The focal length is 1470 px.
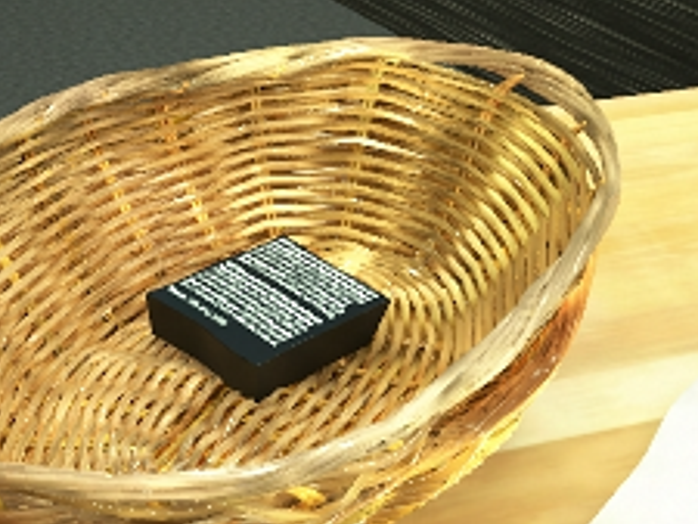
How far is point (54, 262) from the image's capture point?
400 millimetres

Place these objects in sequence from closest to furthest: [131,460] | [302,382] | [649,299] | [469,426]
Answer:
[469,426] → [131,460] → [302,382] → [649,299]

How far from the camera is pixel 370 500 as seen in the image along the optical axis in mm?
297

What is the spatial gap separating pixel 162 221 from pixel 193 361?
0.191 ft

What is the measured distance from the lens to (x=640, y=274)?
506 mm

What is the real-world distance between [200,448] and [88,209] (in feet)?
0.309

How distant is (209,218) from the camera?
0.432 metres

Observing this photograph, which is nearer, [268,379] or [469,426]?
[469,426]

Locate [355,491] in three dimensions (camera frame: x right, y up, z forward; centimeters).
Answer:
(0.1, -4.4, 28.1)

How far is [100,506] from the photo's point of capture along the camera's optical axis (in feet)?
0.890

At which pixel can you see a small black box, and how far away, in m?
(265, 302), 0.382 m

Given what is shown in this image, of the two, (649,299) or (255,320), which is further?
(649,299)

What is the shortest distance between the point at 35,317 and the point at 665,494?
0.174 meters

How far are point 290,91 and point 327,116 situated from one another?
1.4 cm

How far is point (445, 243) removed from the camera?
0.426m

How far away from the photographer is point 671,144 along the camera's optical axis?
23.53 inches

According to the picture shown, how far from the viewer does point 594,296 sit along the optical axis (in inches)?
19.34

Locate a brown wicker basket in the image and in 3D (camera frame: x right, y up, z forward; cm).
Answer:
(373, 181), at (0.7, 2.4, 44.2)

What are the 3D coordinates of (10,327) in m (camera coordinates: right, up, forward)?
(-0.088, -0.017, 0.378)
